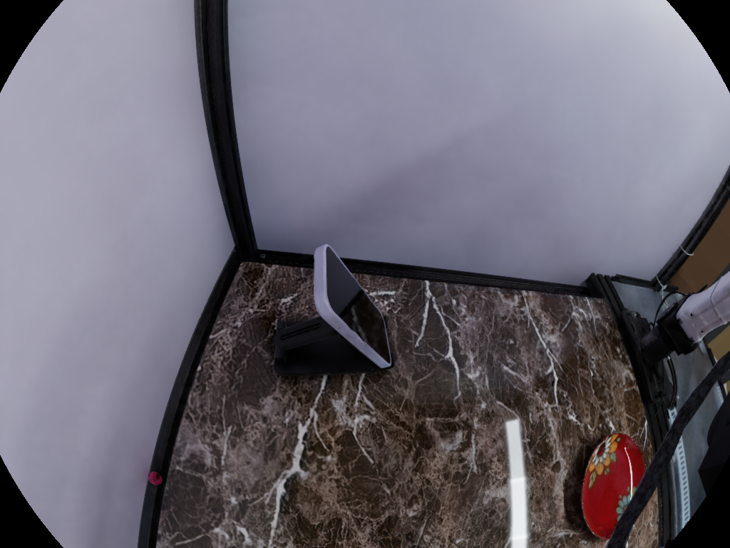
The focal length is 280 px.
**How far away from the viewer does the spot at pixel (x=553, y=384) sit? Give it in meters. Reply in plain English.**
The distance between the lens and the spot at pixel (x=553, y=384) is 0.316 m.

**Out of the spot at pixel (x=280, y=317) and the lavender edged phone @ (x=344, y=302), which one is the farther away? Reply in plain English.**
In this photo, of the spot at pixel (x=280, y=317) and the lavender edged phone @ (x=344, y=302), the more distant one is the spot at pixel (x=280, y=317).

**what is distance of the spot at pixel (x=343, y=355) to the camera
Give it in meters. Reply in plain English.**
The camera sees the spot at pixel (x=343, y=355) at a depth of 0.321 m.

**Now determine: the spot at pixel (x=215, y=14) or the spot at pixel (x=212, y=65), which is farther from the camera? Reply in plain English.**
Of the spot at pixel (x=215, y=14) and the spot at pixel (x=212, y=65), the one farther from the camera is the spot at pixel (x=212, y=65).

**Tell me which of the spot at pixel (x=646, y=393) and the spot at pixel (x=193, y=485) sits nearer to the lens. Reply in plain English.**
From the camera's viewpoint, the closer of the spot at pixel (x=646, y=393) and the spot at pixel (x=193, y=485) is the spot at pixel (x=193, y=485).

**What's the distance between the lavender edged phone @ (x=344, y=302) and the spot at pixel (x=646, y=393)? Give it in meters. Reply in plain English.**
Measured in 3D, the distance from the lavender edged phone @ (x=344, y=302) to the spot at pixel (x=646, y=393) is 0.541 m.

